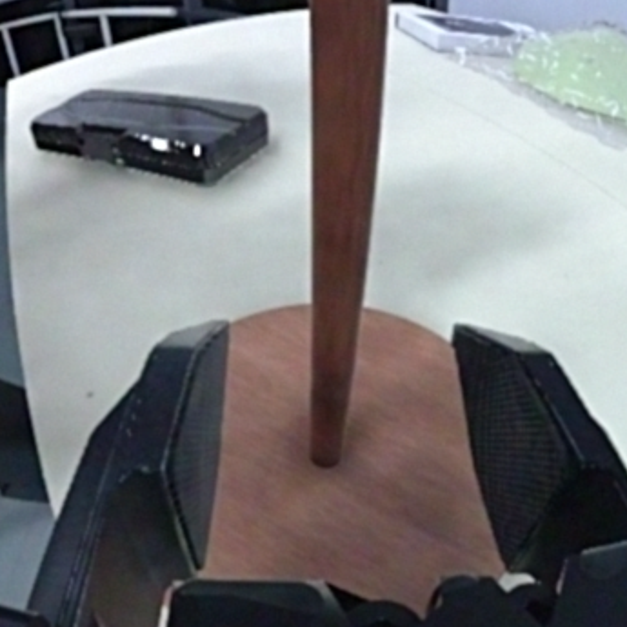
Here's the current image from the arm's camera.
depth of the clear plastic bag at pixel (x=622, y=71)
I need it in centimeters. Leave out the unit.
41.2
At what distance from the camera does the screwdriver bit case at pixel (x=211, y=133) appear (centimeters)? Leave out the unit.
28.0
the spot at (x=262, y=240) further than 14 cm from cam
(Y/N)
Y
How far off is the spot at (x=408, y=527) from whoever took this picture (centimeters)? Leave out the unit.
13.4
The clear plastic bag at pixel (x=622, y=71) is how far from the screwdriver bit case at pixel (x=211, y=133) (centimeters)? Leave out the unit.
46.4
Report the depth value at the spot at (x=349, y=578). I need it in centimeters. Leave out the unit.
12.3
